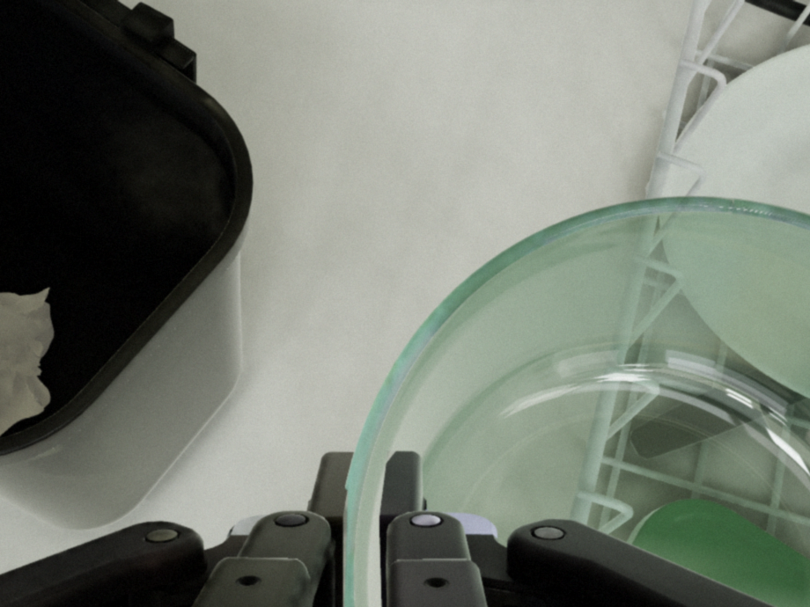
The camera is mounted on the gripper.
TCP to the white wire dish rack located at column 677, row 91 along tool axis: 21.2 cm.
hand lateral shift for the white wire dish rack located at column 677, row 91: 11.0 cm to the right.
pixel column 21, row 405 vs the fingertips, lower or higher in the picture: Higher.
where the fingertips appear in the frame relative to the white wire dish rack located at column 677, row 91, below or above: Below.
